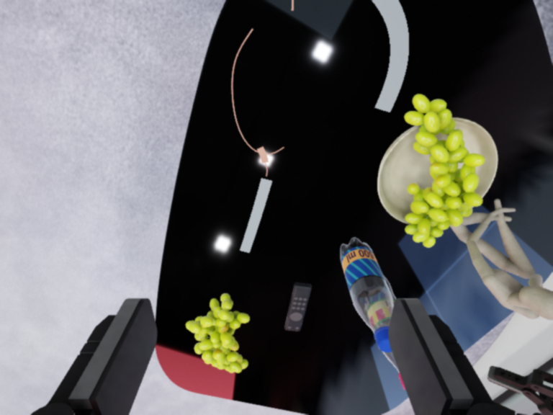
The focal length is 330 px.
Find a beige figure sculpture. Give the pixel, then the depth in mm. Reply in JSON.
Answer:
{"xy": [539, 303], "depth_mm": 457}

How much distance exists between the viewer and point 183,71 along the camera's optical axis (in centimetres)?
85.1

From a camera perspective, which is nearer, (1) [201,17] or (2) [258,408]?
(1) [201,17]

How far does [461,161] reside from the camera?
1.650 ft

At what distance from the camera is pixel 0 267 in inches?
45.38

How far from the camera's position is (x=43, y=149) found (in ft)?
3.108

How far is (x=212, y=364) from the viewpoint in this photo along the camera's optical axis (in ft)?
2.348

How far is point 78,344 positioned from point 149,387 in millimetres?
375

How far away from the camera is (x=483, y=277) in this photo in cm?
52.4

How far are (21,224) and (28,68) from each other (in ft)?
1.662

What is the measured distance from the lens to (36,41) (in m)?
0.814

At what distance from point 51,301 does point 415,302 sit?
4.815ft

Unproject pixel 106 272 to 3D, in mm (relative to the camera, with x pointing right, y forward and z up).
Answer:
(-602, 1169, -231)

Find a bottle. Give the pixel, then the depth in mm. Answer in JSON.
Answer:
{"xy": [363, 286], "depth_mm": 527}

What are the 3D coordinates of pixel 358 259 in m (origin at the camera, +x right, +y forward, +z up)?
(0.145, 0.581, -0.092)

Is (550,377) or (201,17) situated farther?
(201,17)

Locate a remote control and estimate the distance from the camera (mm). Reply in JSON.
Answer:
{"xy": [297, 303], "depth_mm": 720}

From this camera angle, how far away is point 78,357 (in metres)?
0.095

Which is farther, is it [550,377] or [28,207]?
[28,207]

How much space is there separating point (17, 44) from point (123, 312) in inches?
40.32
